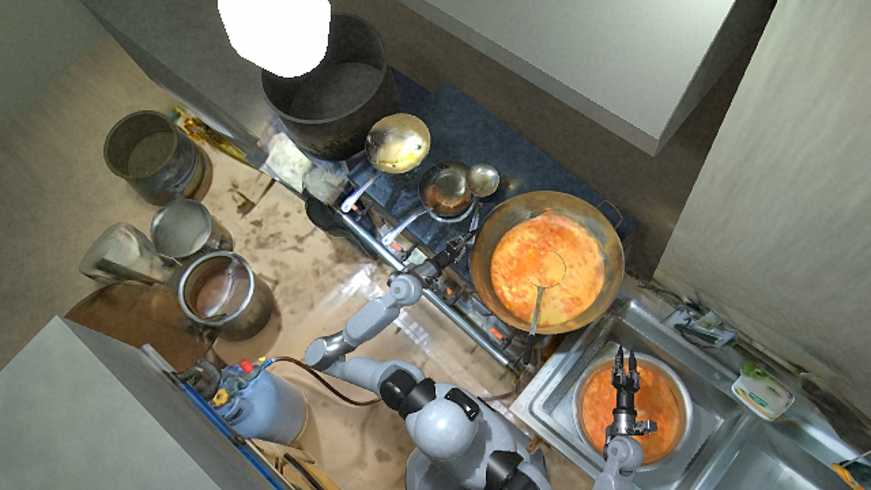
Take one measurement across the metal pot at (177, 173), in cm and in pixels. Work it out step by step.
Physical size ≈ 37.9 cm
Edge pixels: (129, 186), (180, 130)
Size in the image = √((180 - 129)² + (186 - 130)²) = 76 px
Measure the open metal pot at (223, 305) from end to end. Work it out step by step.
Physical size ≈ 46.5 cm
Edge pixels: (203, 255), (248, 340)
Size in the image = √((248 - 203)² + (340 - 255)²) = 96 px
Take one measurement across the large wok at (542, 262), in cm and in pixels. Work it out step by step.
Physical size ≈ 50.9 cm
Edge pixels: (468, 262), (624, 262)
Size in the image = 624 - 468 = 156 px
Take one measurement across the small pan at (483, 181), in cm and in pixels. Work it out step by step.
Physical size ≈ 11.3 cm
Edge pixels: (465, 181), (499, 181)
Size in the image = 499 - 465 = 34 px
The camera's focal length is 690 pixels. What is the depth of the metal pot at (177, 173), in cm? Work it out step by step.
Depth = focal length · physical size / size in the image = 690 · 37.9 / 76 = 344.1 cm
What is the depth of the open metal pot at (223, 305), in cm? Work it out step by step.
Depth = focal length · physical size / size in the image = 690 · 46.5 / 96 = 334.2 cm
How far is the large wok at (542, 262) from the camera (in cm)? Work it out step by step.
Depth = focal length · physical size / size in the image = 690 · 50.9 / 156 = 225.1 cm
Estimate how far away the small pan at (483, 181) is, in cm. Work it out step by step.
Depth = focal length · physical size / size in the image = 690 · 11.3 / 34 = 229.3 cm
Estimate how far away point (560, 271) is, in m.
2.338
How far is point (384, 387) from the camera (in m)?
1.907
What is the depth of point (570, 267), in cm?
234.0
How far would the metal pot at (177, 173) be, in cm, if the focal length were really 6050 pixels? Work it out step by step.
Depth = focal length · physical size / size in the image = 6050 · 37.9 / 76 = 3017.0 cm
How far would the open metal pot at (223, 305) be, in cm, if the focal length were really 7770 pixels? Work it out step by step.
Depth = focal length · physical size / size in the image = 7770 · 46.5 / 96 = 3763.6 cm
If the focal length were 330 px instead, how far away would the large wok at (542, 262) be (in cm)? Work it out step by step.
Depth = focal length · physical size / size in the image = 330 · 50.9 / 156 = 107.7 cm
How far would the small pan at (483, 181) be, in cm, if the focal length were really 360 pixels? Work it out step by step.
Depth = focal length · physical size / size in the image = 360 · 11.3 / 34 = 119.6 cm
